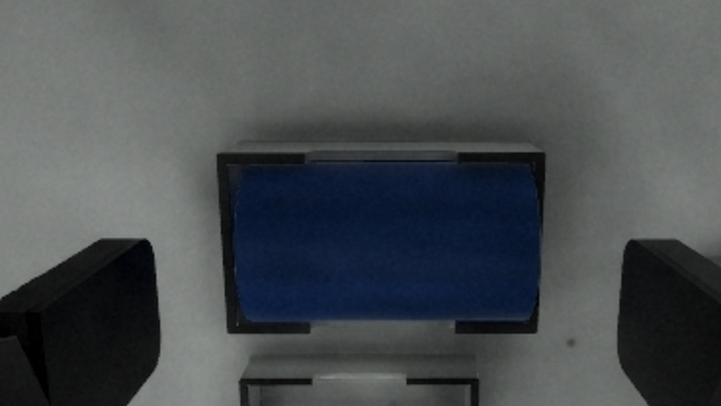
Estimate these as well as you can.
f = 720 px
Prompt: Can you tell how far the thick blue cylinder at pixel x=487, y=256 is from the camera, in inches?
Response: Somewhere near 5.3 in.

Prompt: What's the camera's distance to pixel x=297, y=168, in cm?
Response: 14.5 cm.

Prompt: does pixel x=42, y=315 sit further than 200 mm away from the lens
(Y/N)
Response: N

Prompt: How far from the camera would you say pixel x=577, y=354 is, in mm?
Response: Close to 171 mm.

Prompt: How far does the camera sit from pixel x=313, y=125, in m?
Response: Its depth is about 0.164 m.

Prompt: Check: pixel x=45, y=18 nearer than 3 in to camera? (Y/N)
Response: N

